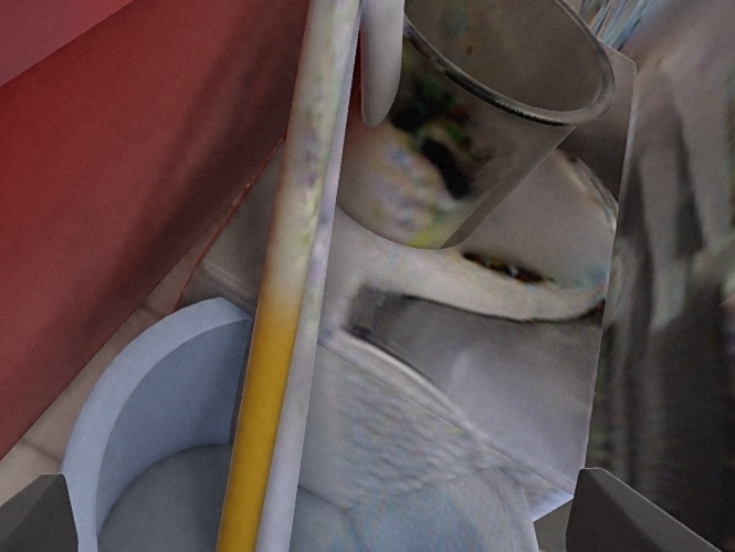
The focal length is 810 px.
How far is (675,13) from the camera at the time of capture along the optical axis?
1143 mm

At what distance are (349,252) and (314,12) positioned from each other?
0.202m

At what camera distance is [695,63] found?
96.3cm

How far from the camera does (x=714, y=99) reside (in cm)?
85.5

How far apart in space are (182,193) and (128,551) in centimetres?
29.6

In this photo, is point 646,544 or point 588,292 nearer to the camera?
point 646,544

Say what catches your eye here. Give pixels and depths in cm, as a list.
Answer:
- light grey pole [269,550]: 55.5 cm

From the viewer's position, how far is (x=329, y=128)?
1.573 ft

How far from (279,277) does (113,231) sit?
0.142 metres

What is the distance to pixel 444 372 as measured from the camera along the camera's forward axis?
58.7 cm

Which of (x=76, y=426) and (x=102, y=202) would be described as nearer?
(x=76, y=426)

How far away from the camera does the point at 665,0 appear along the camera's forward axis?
122.5 cm

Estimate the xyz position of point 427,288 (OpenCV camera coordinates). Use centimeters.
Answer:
(4.5, 1.0, 63.0)

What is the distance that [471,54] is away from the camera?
70.3cm

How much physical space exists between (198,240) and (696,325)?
1.784ft

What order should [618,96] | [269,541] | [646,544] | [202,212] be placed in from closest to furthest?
[646,544] → [269,541] → [202,212] → [618,96]

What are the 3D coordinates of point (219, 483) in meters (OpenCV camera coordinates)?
(-0.120, 0.168, 0.646)

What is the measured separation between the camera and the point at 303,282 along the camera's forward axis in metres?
0.506
